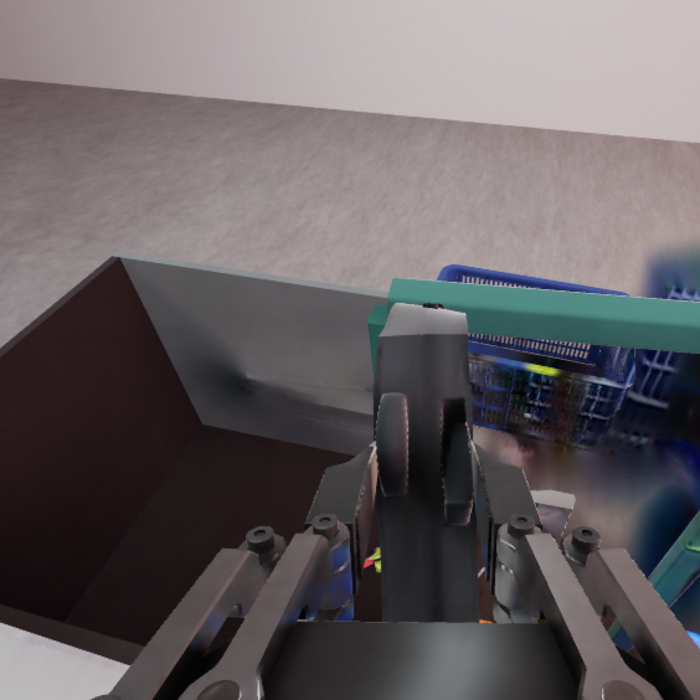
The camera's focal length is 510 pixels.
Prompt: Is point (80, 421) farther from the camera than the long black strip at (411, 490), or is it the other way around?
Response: point (80, 421)

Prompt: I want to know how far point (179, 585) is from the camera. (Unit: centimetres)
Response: 104.9 centimetres

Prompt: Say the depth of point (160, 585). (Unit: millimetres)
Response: 1054 millimetres

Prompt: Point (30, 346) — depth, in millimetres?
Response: 886 millimetres

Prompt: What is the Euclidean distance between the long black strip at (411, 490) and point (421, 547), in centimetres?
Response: 1.8 centimetres

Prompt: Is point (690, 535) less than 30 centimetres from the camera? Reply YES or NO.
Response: NO

